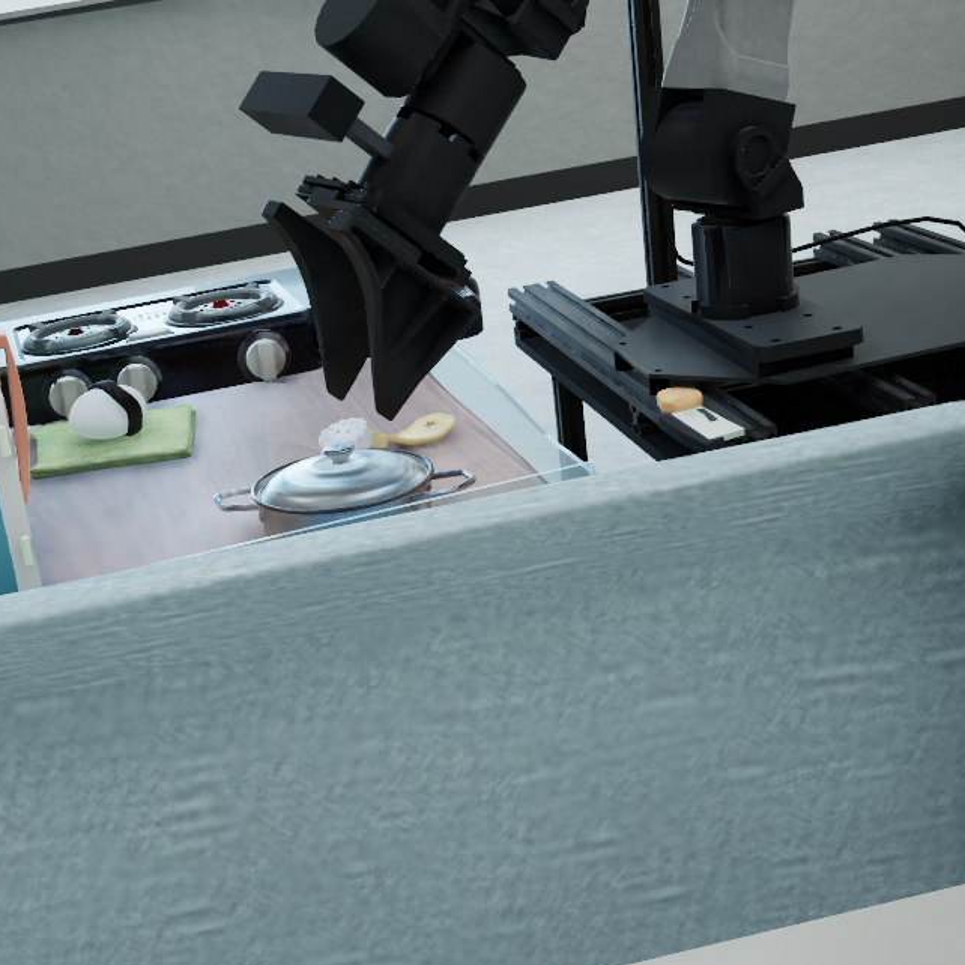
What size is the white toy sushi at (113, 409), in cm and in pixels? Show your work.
Actual size ~ 4.9 cm
Edges: (71, 409), (145, 409)
Size in the image = 145 - 71 = 74 px
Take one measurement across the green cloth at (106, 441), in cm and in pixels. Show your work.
Actual size ~ 10.5 cm
Edges: (36, 452), (195, 429)
Size in the image = sqrt((195 - 36)**2 + (452 - 429)**2) = 161 px
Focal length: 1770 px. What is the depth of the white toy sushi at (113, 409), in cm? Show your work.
Distance from the camera = focal length * actual size / size in the image = 1770 * 4.9 / 74 = 117.2 cm
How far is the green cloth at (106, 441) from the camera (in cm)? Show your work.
Distance from the camera = focal length * actual size / size in the image = 1770 * 10.5 / 161 = 115.4 cm
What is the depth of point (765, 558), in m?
0.700
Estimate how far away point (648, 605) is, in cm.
69.7
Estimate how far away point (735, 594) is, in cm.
70.2
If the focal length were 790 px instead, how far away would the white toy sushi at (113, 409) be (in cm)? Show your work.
Distance from the camera = focal length * actual size / size in the image = 790 * 4.9 / 74 = 52.3 cm
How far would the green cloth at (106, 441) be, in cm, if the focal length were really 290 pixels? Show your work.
Distance from the camera = focal length * actual size / size in the image = 290 * 10.5 / 161 = 18.9 cm
